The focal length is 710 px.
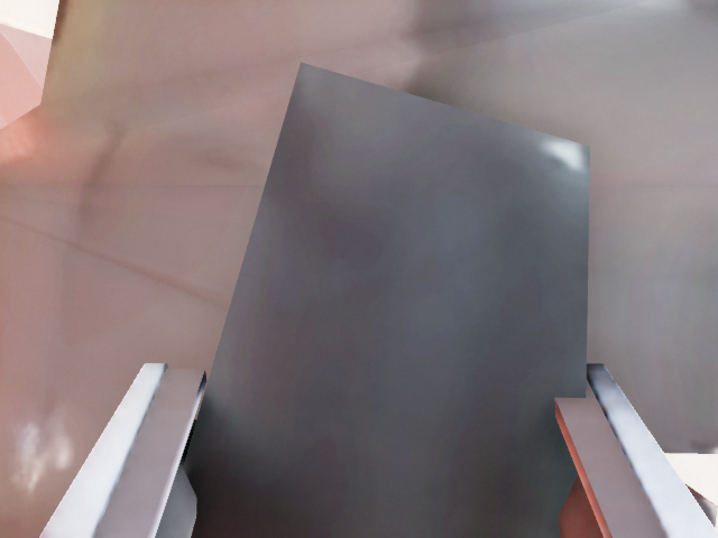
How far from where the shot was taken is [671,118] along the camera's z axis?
7.11 inches

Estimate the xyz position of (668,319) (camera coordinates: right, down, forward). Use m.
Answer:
(0.084, 0.014, 0.191)

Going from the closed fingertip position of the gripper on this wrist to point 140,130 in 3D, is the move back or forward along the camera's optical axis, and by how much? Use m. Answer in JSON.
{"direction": "forward", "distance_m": 0.041}

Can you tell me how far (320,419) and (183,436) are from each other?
0.082 feet

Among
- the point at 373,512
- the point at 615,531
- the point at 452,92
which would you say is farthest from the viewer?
the point at 452,92

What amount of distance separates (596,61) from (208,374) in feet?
0.417

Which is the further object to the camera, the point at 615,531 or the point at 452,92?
the point at 452,92

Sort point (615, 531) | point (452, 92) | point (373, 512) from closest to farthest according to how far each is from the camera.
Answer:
point (615, 531), point (373, 512), point (452, 92)

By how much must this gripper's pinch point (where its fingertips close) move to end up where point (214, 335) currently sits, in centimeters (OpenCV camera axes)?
(-4.2, -0.7, 4.4)

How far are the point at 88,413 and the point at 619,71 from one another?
16.1 cm

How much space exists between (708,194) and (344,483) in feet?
0.426

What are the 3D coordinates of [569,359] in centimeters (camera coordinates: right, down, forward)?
(3.8, 1.7, 13.0)

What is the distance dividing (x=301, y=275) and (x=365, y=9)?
0.275 feet

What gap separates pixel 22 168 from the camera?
0.645ft

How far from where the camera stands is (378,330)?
132 mm

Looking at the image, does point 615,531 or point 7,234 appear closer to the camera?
point 615,531

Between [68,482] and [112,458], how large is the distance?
0.086m

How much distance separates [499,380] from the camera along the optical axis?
0.425 feet

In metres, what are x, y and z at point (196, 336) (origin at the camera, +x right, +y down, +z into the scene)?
(-0.044, 0.018, 0.192)

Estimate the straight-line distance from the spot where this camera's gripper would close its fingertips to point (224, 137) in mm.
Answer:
82

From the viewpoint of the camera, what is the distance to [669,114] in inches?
7.09

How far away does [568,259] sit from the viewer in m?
0.132

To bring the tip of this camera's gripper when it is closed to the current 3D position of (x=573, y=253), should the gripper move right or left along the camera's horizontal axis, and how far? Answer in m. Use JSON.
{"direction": "right", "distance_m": 0.037}

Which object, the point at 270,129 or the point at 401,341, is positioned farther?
the point at 270,129

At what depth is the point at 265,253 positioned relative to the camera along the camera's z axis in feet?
0.442

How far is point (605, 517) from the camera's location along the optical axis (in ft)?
0.337

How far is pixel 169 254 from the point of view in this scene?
196 mm
